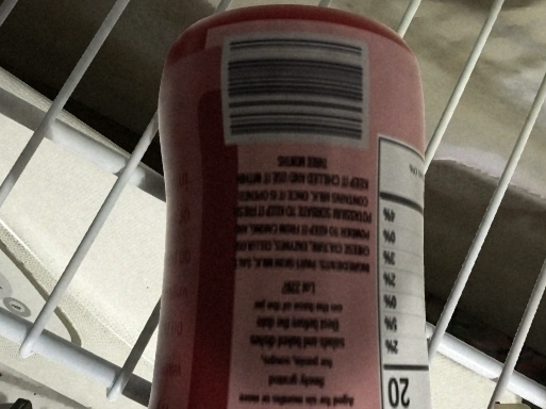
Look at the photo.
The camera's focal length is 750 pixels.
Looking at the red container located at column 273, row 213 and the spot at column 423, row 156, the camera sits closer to the red container located at column 273, row 213.
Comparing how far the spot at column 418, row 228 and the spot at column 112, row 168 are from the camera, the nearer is the spot at column 418, row 228.
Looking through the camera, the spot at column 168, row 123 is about 17 centimeters away.
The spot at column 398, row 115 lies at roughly 16 centimeters from the camera.
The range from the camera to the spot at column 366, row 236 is 15 centimeters.
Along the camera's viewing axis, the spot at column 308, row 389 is 14 centimeters out.
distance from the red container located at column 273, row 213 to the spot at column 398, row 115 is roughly 4 centimeters
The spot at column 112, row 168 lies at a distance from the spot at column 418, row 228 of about 9 centimeters.
